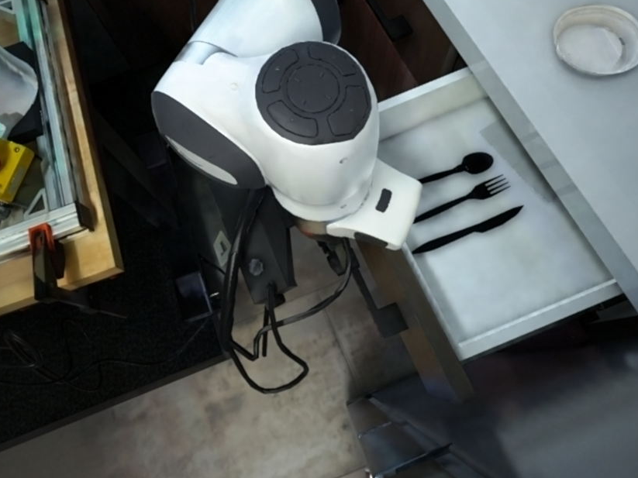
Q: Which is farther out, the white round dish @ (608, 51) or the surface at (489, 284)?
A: The surface at (489, 284).
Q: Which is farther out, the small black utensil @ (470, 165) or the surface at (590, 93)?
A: The small black utensil @ (470, 165).
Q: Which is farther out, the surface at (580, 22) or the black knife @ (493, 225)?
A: The black knife @ (493, 225).
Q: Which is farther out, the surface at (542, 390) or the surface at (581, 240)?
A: The surface at (581, 240).
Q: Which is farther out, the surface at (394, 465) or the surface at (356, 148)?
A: The surface at (394, 465).
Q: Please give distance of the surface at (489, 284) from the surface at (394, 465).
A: 285 mm.
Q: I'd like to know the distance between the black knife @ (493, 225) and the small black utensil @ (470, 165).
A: 87 mm.
